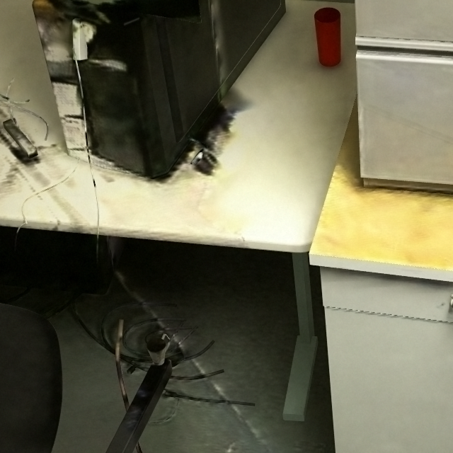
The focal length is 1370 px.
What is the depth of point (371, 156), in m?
2.353
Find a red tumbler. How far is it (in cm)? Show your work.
Location: (328, 50)
Opposite edges: (327, 7), (328, 66)
Span in the image = sqrt((328 - 327)^2 + (66 - 7)^2) = 59 px
Physical span ≈ 12.9 cm
Distance from the camera = focal length * physical span / span in the image = 1370 * 12.9 / 59 = 299.5 cm
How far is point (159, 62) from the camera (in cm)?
261.2
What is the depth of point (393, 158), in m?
2.350
